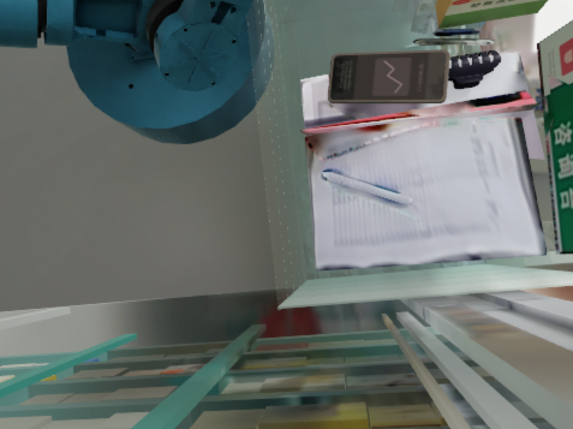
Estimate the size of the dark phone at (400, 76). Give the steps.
Real span ≈ 16.2 cm
Opposite edges: (329, 76), (447, 76)
Span in the image = 447 - 329 = 118 px
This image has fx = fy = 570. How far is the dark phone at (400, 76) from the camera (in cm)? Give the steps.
Distance from the camera = focal length · real span / span in the image = 570 · 16.2 / 118 = 78.3 cm
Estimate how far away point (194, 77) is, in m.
0.515
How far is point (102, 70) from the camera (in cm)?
154.9
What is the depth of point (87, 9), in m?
0.511
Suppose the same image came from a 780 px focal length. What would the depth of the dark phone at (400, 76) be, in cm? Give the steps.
Distance from the camera = focal length · real span / span in the image = 780 · 16.2 / 118 = 107.1 cm
